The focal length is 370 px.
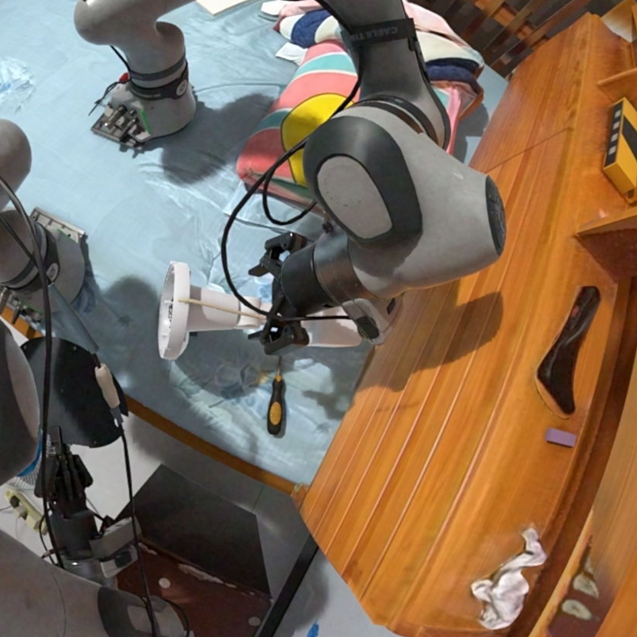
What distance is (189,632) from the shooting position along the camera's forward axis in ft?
1.14

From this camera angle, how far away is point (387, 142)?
23.2cm

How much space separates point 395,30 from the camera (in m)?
0.25

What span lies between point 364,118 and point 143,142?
2.245 feet

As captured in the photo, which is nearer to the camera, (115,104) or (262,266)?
(262,266)

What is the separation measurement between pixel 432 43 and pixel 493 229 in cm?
75.3

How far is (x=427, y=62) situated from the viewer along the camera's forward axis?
66.7 centimetres

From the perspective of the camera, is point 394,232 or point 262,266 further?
point 262,266

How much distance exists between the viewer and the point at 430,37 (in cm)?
68.8

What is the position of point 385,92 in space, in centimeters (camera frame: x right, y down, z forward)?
(5.2, -20.7, 29.1)

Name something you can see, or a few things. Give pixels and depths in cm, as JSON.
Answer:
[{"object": "yellow packet", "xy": [629, 137], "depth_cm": 43.6}, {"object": "tissue", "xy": [510, 594], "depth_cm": 26.0}]

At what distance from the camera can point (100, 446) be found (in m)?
0.44

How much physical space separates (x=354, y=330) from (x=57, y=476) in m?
0.54

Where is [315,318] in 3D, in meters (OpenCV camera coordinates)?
(-0.003, 0.000, 0.433)

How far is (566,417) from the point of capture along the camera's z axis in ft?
1.11

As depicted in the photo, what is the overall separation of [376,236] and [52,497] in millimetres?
512

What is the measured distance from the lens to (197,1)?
0.79 m

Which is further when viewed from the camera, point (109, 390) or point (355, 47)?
point (109, 390)
